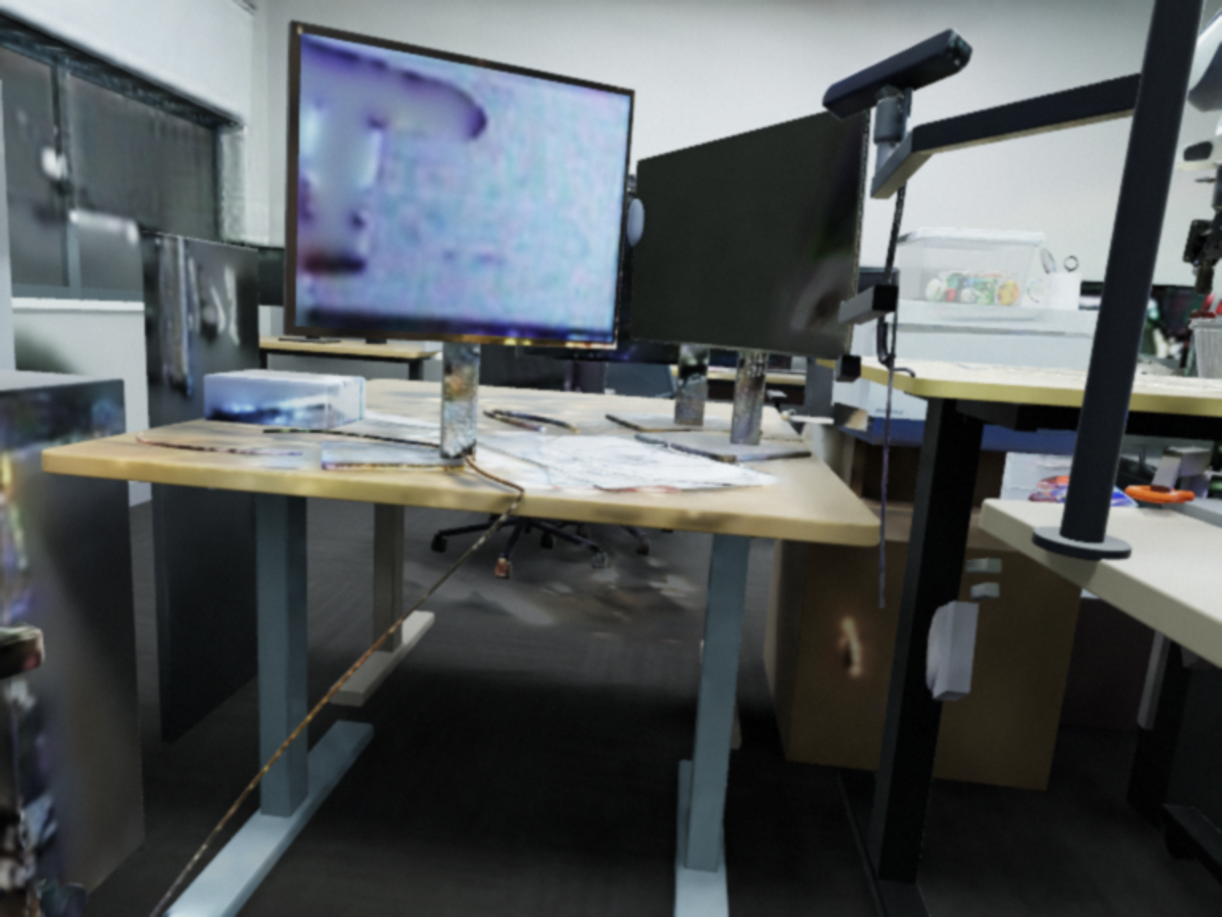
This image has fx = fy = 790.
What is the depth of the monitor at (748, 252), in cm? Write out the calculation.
True size ≈ 51.7 cm
Edges: (739, 461), (754, 129)
Size in the image = √((754 - 739)² + (461 - 129)²) = 332 px
Depth = focal length × true size / size in the image = 790 × 51.7 / 332 = 123.0 cm
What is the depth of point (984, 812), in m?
1.594
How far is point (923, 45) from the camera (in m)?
0.739
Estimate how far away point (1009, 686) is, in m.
1.652
